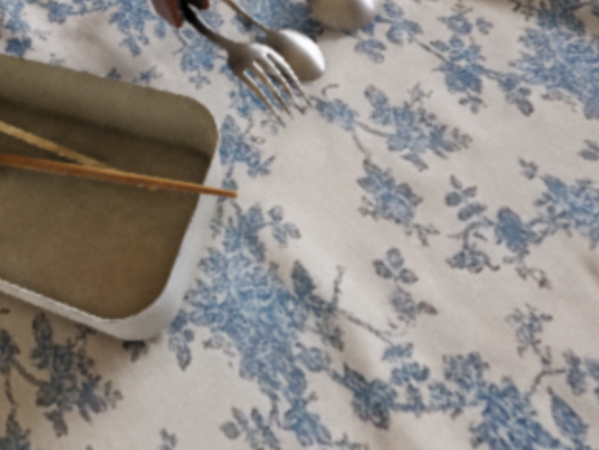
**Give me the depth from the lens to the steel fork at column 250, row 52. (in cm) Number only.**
31.7

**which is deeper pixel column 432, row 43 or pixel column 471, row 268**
pixel column 432, row 43

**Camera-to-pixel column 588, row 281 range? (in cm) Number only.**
32.4

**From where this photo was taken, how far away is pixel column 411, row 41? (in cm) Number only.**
37.3

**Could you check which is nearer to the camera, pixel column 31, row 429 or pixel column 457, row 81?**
pixel column 31, row 429

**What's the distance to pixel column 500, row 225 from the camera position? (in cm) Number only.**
33.2

